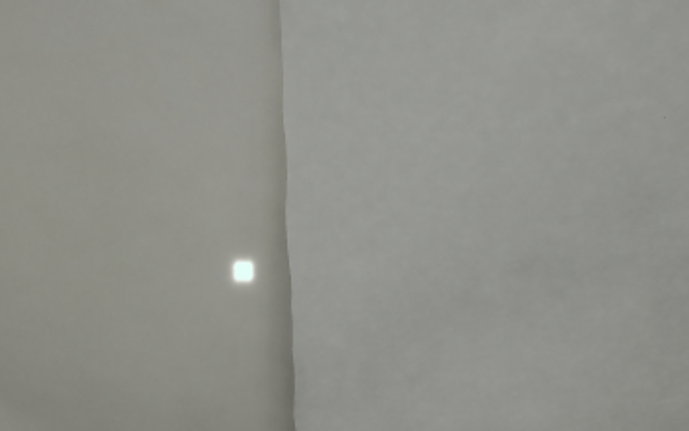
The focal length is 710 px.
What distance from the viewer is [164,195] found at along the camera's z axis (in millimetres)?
97

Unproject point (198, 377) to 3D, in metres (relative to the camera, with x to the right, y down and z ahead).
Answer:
(-0.023, 0.025, 0.111)

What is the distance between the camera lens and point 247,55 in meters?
0.089

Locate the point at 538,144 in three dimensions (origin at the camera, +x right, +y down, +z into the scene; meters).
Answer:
(0.025, -0.009, 0.093)

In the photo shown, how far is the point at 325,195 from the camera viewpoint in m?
0.095

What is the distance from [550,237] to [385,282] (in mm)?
24

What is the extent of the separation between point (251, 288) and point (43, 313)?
0.104ft

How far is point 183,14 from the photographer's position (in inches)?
3.41

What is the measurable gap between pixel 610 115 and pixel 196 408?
0.249 feet

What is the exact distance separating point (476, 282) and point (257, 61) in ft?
0.144

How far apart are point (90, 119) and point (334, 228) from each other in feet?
0.117

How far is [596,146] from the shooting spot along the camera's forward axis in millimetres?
93

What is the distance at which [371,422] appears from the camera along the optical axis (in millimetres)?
111

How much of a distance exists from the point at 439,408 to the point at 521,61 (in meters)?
0.055

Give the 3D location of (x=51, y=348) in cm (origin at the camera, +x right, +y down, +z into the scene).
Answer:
(-4.5, 2.0, 10.8)

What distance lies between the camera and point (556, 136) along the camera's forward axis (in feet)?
0.302

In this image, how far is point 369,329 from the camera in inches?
4.09

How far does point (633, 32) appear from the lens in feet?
0.284
